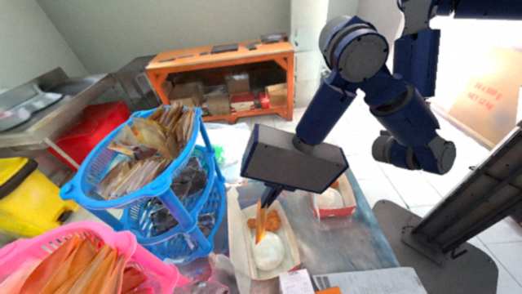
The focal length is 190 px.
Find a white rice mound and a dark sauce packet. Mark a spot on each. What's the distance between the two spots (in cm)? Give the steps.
White rice mound: pixel (263, 249), depth ≈ 47.5 cm
Dark sauce packet: pixel (199, 176), depth ≈ 49.4 cm
Offset in the image plane ≈ 25.1 cm
Depth offset = 49.4 - 47.5 = 1.9 cm
Total distance = √(offset in the image plane² + depth offset²) = √(25.1² + 1.9²) = 25.2 cm
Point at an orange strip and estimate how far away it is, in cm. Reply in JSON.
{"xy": [261, 216], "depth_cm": 39.0}
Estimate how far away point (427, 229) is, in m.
0.884
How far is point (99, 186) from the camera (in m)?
0.299
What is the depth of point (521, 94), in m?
0.375
